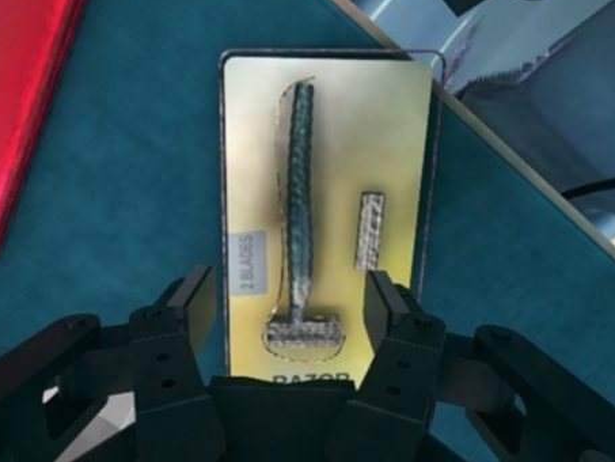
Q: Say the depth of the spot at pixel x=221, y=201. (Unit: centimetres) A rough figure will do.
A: 19 centimetres
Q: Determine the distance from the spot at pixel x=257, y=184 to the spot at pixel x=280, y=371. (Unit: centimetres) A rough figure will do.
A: 10 centimetres
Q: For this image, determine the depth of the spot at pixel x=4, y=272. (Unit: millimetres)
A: 205 millimetres
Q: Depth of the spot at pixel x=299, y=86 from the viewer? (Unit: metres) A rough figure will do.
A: 0.17 metres
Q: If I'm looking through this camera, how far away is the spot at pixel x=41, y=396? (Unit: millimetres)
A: 85 millimetres
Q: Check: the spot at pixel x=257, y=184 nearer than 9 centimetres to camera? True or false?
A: False
